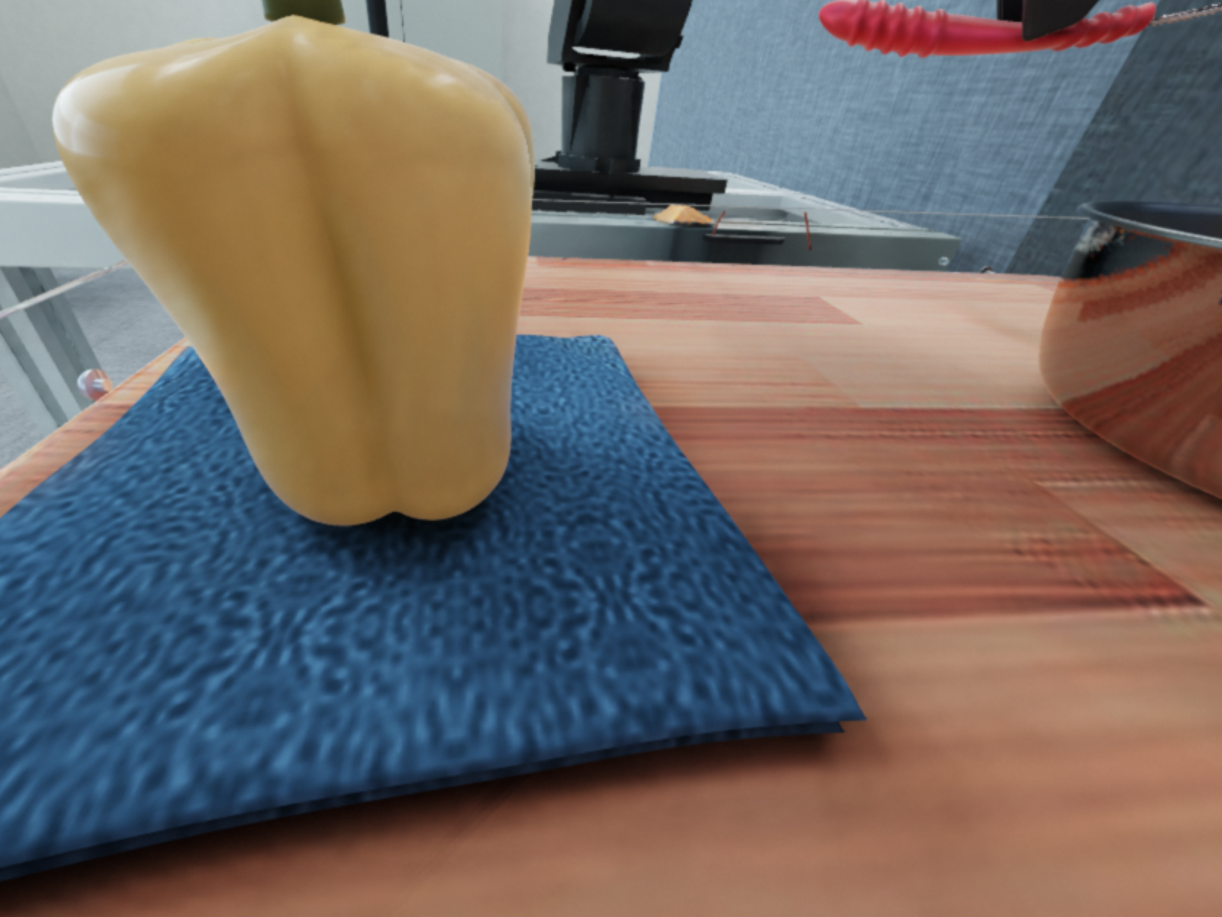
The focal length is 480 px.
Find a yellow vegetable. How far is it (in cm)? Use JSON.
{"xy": [407, 234], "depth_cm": 4.4}
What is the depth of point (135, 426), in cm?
8.7
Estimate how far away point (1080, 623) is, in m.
0.073
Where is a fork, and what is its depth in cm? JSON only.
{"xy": [975, 32], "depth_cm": 14.1}
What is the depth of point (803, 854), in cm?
4.8
